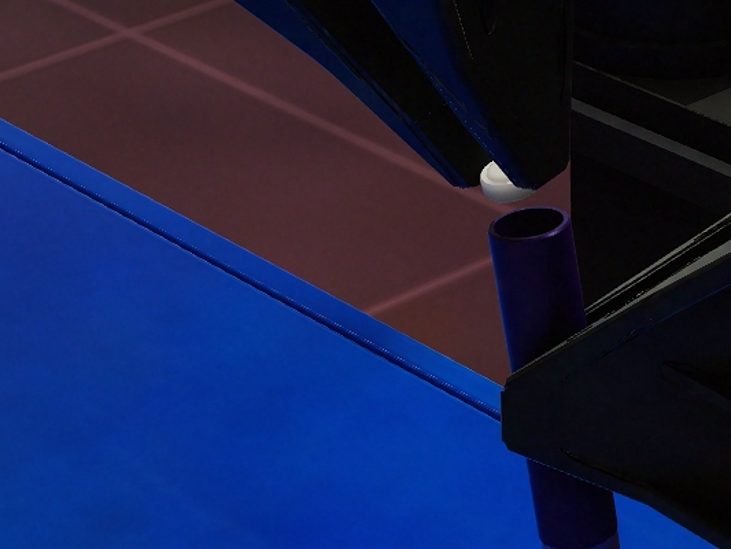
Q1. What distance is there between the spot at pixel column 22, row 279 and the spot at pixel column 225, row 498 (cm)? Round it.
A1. The distance is about 12 cm.

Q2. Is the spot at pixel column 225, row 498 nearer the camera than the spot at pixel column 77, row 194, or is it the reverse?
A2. The spot at pixel column 225, row 498 is nearer the lens.

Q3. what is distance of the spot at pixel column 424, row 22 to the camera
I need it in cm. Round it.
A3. It's about 40 cm away.

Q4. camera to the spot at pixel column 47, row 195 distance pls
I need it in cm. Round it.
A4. 78 cm, roughly.

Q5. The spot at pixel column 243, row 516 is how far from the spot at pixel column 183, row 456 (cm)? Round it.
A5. Estimated: 3 cm.

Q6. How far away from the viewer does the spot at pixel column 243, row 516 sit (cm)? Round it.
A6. I'd say 64 cm.

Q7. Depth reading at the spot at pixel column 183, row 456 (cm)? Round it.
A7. The spot at pixel column 183, row 456 sits about 66 cm away.

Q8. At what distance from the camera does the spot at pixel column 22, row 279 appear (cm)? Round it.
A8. The camera is 74 cm from the spot at pixel column 22, row 279.

